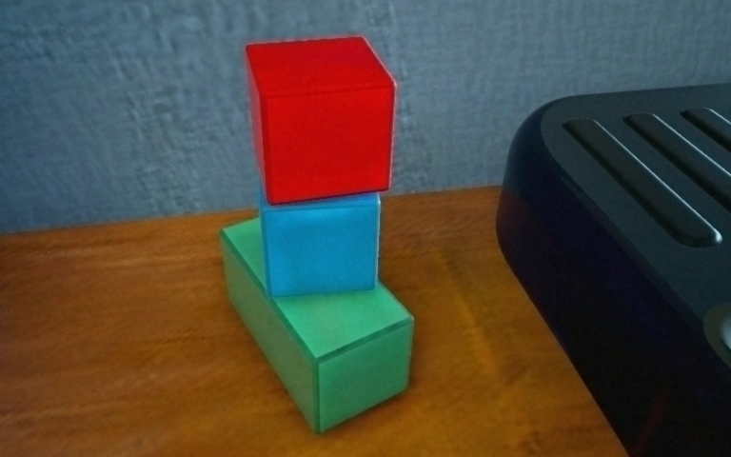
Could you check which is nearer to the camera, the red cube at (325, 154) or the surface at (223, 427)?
the red cube at (325, 154)
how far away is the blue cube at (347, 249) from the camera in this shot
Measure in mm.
roughly 158 mm
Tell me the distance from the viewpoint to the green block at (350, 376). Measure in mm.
roughly 159 mm
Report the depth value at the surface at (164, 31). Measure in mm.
roughly 205 mm
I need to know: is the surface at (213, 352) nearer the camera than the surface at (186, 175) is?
yep
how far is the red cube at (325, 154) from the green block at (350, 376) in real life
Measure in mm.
roughly 57 mm
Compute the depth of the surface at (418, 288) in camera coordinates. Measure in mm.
roughly 214 mm
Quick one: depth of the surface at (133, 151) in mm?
roughly 228 mm
